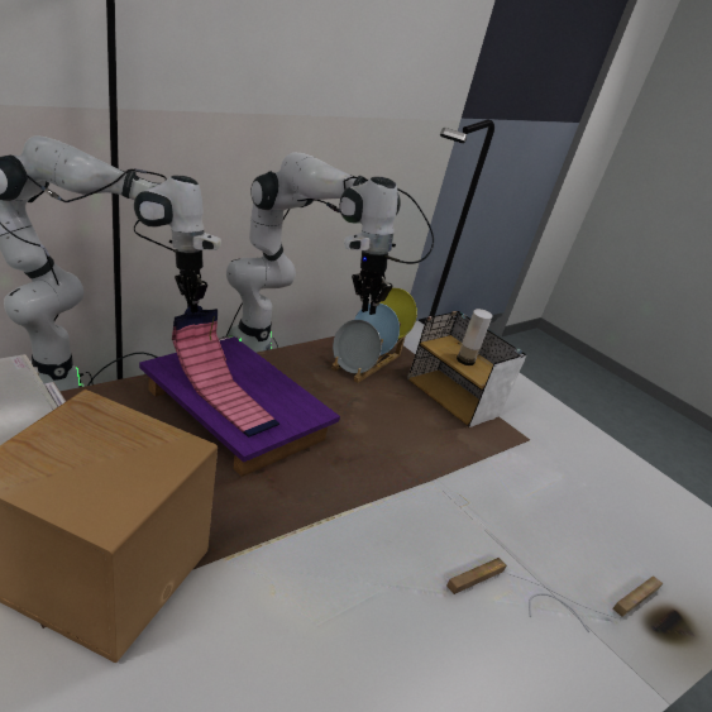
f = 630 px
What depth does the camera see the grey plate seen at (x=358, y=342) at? 7.3 feet
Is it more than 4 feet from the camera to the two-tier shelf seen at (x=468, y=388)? Yep
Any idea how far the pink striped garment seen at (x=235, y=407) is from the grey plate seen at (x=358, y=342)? 2.0 feet
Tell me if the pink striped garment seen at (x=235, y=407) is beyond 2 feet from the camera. Yep
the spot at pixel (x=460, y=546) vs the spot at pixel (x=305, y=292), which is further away The spot at pixel (x=305, y=292)
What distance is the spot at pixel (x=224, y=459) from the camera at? 5.6 feet
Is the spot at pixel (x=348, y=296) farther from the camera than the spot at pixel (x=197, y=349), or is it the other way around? The spot at pixel (x=348, y=296)
